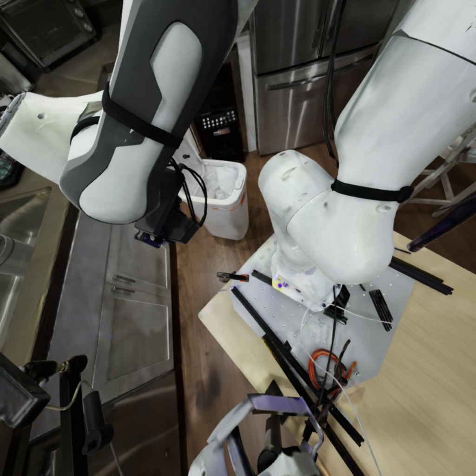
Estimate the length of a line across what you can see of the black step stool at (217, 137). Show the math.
Physical size: about 28.8 cm
Opposite edges: (206, 140), (238, 133)
Size in pixels = sqrt((238 - 206)^2 + (140 - 133)^2) = 33 px
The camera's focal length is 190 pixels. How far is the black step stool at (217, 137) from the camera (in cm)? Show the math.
Depth = focal length * physical size / size in pixels = 190 * 28.8 / 33 = 165.8 cm
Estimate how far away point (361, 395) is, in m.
0.496
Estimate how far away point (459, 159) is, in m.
0.942
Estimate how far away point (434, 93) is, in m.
0.149
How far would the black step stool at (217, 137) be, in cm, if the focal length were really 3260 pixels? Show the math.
Depth = focal length * physical size / size in pixels = 3260 * 28.8 / 33 = 2845.1 cm
